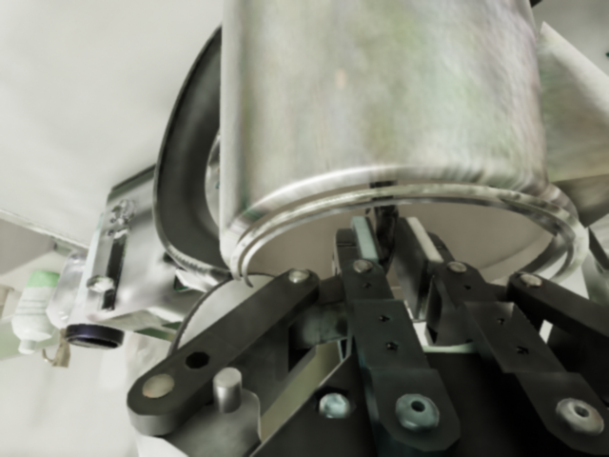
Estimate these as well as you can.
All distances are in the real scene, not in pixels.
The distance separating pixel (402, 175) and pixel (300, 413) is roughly 5.7 centimetres.
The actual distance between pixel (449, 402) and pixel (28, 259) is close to 90.4 centimetres.
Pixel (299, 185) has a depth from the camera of 10.6 centimetres.
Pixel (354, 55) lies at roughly 11.3 centimetres from the camera.
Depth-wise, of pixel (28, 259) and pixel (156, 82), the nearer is pixel (156, 82).
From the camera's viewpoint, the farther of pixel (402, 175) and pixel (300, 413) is pixel (402, 175).
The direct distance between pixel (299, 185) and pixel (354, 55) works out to 3.8 centimetres.
